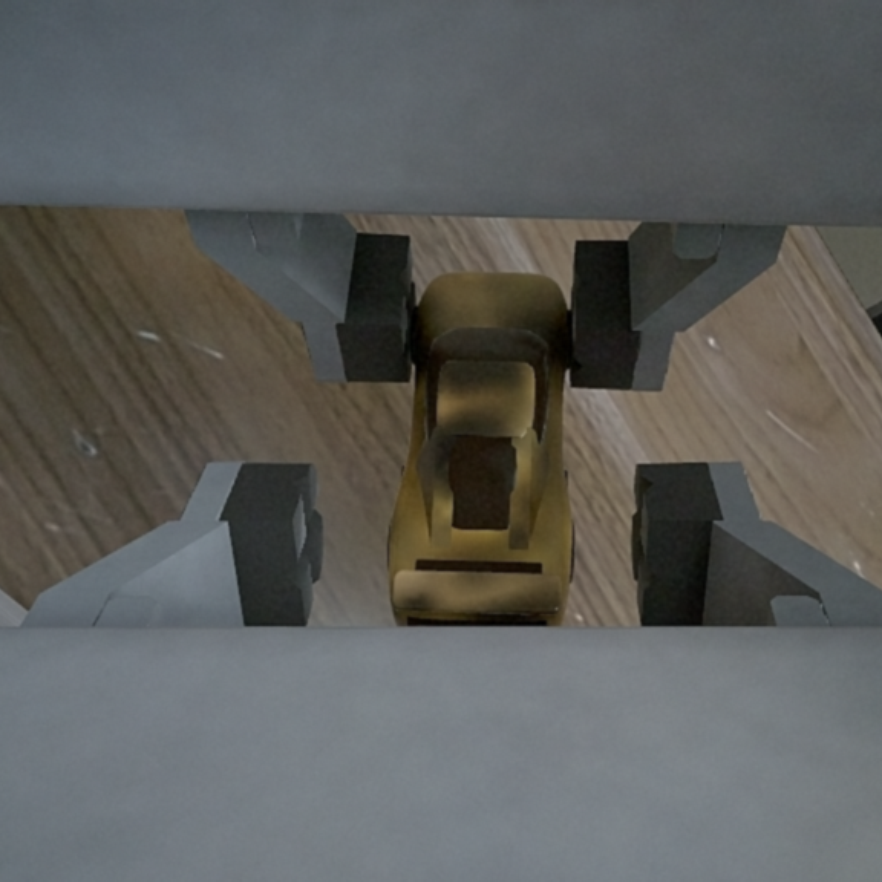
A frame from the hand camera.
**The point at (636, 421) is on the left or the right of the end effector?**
Right.

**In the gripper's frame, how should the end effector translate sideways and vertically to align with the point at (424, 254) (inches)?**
0.9 inches left / 1.4 inches down.

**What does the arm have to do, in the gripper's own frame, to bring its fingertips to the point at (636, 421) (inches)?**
1.7 inches right / 3.4 inches down / 7.0 inches forward.

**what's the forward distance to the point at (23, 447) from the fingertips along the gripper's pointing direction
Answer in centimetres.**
11.6 centimetres.

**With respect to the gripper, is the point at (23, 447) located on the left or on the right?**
Left.

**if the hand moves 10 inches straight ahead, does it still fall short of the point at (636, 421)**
No.

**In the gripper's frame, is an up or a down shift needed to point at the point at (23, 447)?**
Down.

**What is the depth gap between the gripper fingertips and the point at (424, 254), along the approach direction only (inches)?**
7.6 inches.

